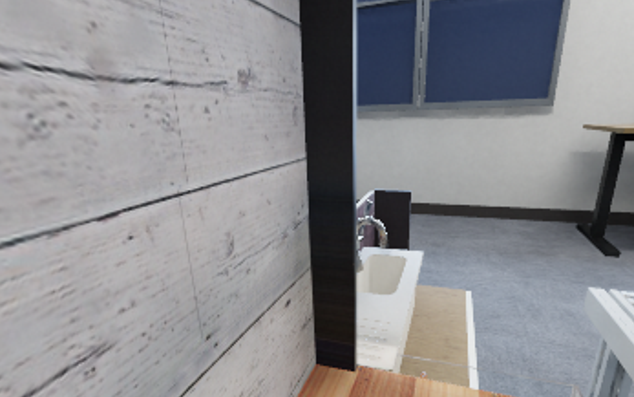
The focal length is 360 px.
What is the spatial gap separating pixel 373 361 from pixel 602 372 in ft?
1.39

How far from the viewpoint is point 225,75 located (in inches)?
8.73

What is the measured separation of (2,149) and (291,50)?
0.23m

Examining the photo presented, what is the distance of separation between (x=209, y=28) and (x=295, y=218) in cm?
16.1

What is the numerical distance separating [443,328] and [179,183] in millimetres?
609

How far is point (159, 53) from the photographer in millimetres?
175

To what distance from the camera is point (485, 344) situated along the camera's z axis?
1.27m

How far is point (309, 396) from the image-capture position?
0.34 meters

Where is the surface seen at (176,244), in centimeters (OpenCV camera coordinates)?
(-7.1, 2.6, 18.3)

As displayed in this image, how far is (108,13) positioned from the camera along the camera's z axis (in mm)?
151

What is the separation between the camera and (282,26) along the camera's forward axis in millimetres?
287

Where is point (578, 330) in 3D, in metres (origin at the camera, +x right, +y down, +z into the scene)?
(1.038, 0.534, 1.337)

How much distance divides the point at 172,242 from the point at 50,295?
6.0cm

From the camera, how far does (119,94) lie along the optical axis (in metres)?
0.15

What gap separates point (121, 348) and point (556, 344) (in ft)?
5.09

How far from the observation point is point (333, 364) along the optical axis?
0.38 metres

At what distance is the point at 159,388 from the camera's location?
172 mm

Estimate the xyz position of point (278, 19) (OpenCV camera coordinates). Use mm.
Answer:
(-27, -126, 282)
